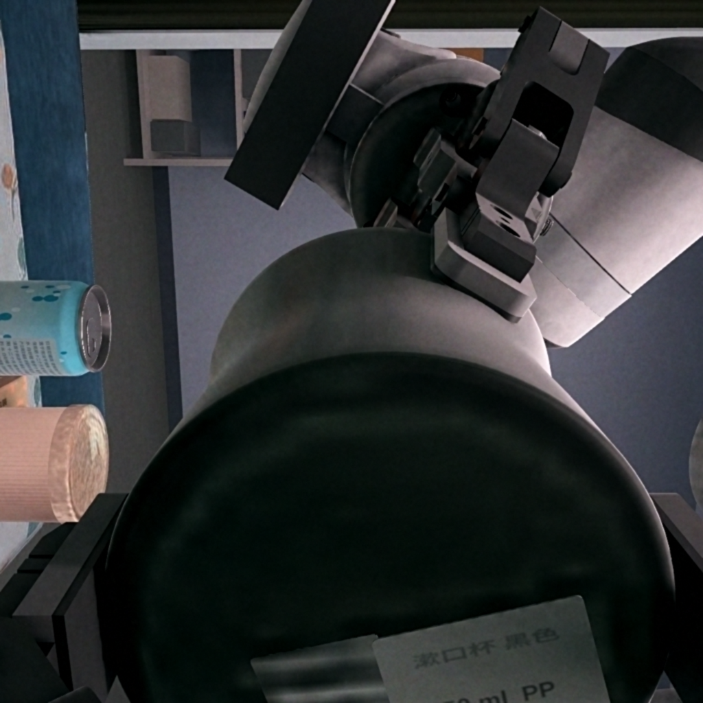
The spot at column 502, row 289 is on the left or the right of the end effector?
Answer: right
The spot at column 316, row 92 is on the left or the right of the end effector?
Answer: left
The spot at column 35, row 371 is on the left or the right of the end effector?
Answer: left
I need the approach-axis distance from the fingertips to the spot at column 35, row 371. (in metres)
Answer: 0.280
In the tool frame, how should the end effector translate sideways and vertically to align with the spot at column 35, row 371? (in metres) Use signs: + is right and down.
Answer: (-0.186, 0.060)
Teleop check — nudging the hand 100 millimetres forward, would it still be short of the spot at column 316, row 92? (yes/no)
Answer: Yes.
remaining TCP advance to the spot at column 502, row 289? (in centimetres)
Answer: 2.4
